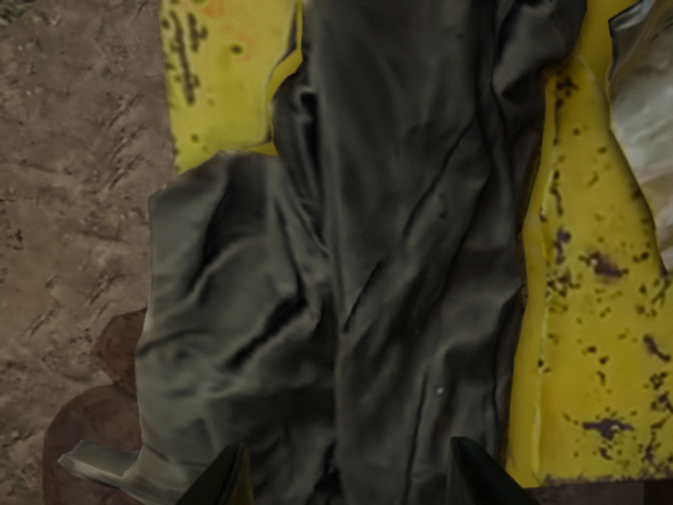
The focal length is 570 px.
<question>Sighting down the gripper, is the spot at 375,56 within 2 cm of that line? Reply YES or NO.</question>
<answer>NO</answer>
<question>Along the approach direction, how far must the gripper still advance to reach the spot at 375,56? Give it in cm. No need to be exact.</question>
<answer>roughly 19 cm</answer>
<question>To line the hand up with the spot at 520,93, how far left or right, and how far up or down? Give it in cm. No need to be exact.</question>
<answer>8 cm right and 3 cm up</answer>
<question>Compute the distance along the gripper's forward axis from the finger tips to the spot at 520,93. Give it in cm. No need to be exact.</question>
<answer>roughly 19 cm</answer>
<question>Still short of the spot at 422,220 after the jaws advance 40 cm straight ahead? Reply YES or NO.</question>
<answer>NO</answer>
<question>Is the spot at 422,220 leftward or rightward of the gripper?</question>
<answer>right</answer>
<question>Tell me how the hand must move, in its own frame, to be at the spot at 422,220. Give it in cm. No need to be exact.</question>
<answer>4 cm right, 2 cm down and 17 cm forward</answer>
